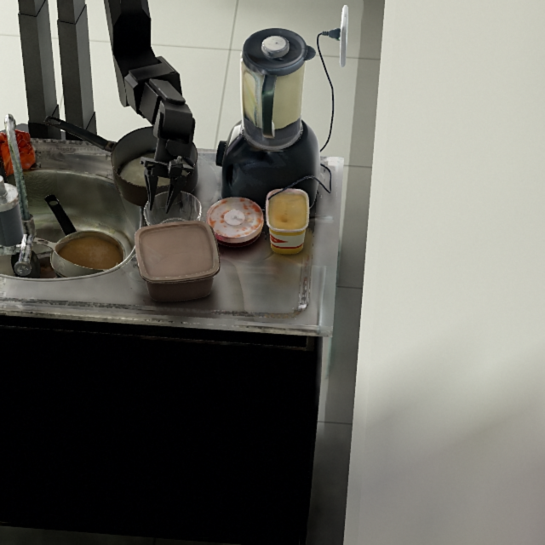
### Say the depth of the container at (174, 292). Roughly is fine.
I'd estimate 4.2m.

### Guess how far the round lid at (241, 231) is from the lens. Roughly is fine.
I'd estimate 4.3m.

### what is distance between the blender jug at (282, 125) and the yellow margarine tub at (283, 208)
Roughly is fine.
My estimate is 0.2m.

### distance camera the blender jug at (282, 125)
Roughly is fine.
It's roughly 4.2m from the lens.

### How far is the yellow margarine tub at (283, 208) from where the picture was taken? Roughly is fine.
Looks like 4.3m.

### What is the distance between the camera and the surface at (82, 415)? Roughly is fine.
The surface at (82, 415) sits about 4.4m away.

### How far does the camera sit from the surface at (224, 197)? Roughly is fine.
That's 4.4m.

### Is the surface at (69, 274) less than 7.6m away from where the picture was taken? Answer yes or no.
yes

